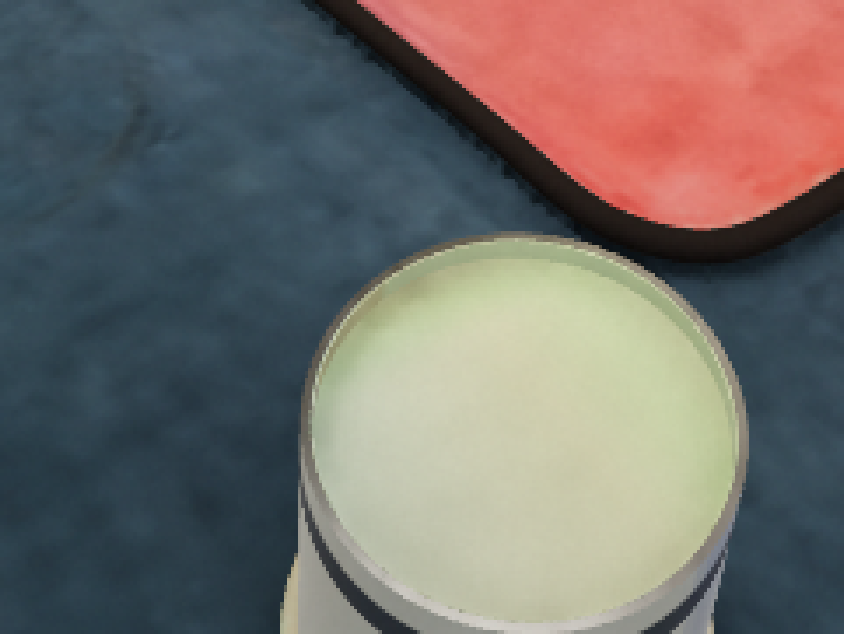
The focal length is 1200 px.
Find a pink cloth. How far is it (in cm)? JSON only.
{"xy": [754, 8], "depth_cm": 30.7}
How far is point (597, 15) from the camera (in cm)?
30.7
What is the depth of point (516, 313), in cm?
16.5
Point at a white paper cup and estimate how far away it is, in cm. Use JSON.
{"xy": [548, 565], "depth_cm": 14.3}
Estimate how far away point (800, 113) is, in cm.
28.5
